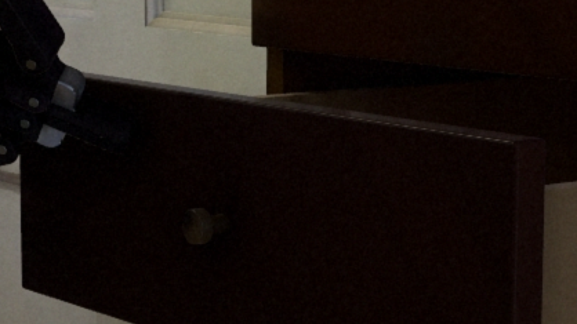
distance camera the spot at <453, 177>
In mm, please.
726 mm

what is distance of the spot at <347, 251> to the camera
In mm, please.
780 mm

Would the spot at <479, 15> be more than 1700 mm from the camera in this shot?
no

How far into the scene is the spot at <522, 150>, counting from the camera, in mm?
700 mm

